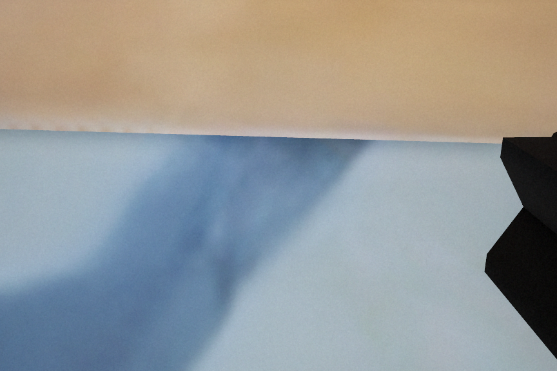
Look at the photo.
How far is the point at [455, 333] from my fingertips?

about 6.2 inches

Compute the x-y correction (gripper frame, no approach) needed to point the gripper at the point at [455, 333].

right: 3.2 inches / down: 3.6 inches

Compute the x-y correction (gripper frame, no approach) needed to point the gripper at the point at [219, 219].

left: 0.2 inches / down: 2.0 inches

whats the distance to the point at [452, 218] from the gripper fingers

about 5.5 inches

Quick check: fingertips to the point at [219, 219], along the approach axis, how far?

about 4.2 inches

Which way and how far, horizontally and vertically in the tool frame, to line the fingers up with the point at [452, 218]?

right: 3.1 inches / down: 2.0 inches

